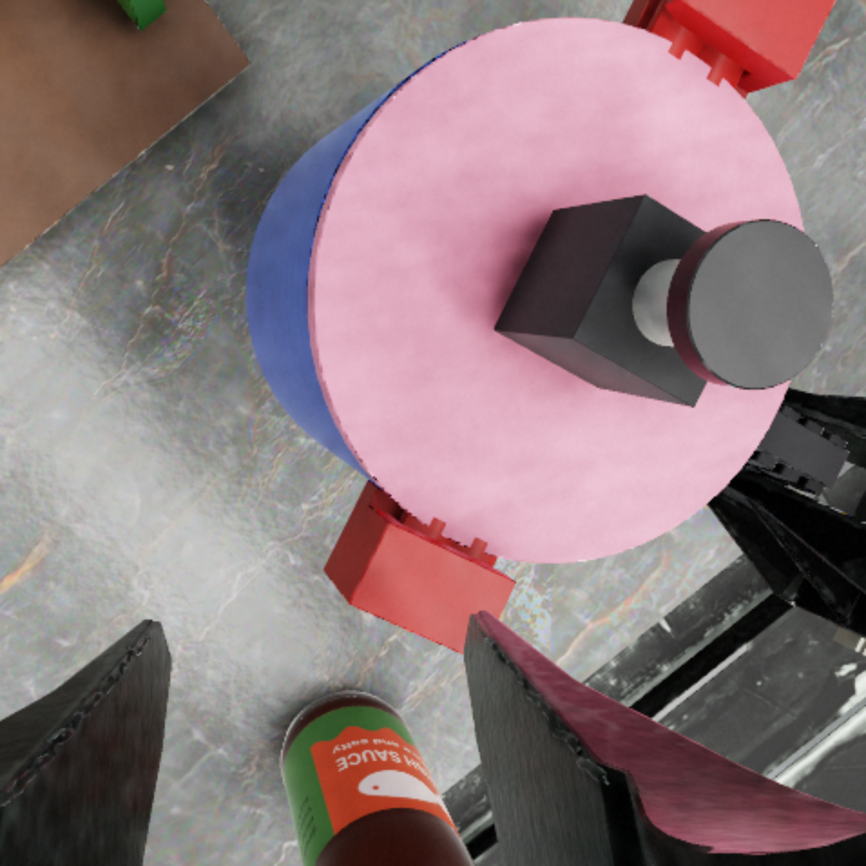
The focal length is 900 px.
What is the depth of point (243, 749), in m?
0.341
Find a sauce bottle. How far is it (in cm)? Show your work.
Position in the image: (332, 752)
Endpoints: (295, 832), (441, 800)
Size in pixels = √((441 - 295)² + (832 - 800)²) = 149 px
Physical size ≈ 4.9 cm
Distance = focal length × physical size / size in pixels = 900 × 4.9 / 149 = 29.6 cm
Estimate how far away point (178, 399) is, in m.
0.308
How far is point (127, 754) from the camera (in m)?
0.120
